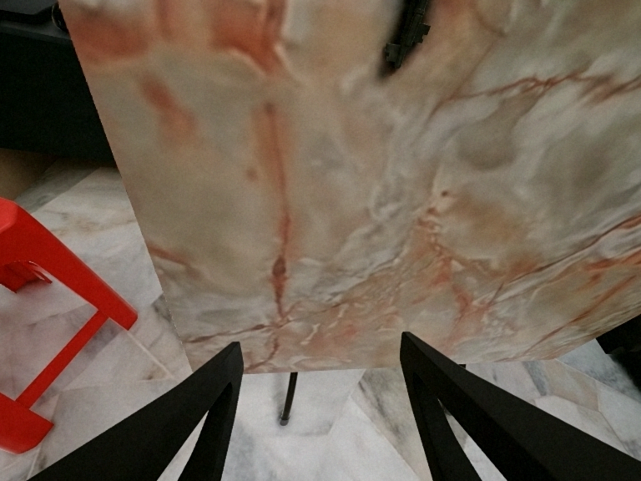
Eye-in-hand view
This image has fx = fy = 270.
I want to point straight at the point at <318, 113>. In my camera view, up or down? up
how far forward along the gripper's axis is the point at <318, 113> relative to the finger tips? 5.7 in
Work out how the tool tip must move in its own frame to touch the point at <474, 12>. right 4.0 in, then up 6.1 in, then forward 5.1 in
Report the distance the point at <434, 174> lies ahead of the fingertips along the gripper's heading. 7.0 in
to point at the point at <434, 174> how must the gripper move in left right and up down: right 4.5 in, then up 1.7 in
